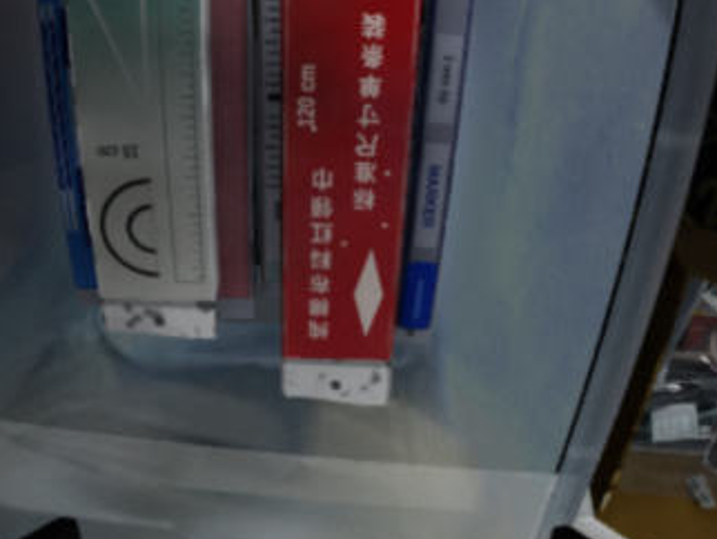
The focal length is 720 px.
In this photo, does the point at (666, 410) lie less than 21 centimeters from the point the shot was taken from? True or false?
False
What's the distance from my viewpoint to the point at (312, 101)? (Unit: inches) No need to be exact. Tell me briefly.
From the viewpoint of this photo, the point at (312, 101) is 13 inches away.
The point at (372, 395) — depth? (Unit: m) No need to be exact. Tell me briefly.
In camera coordinates, the point at (372, 395) has a depth of 0.40 meters.
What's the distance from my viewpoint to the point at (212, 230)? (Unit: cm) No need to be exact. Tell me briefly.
From the viewpoint of this photo, the point at (212, 230) is 36 centimeters away.
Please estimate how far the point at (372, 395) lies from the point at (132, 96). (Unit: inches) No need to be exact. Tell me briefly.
The distance of the point at (372, 395) from the point at (132, 96) is about 8 inches.
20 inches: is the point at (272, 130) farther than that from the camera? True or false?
False
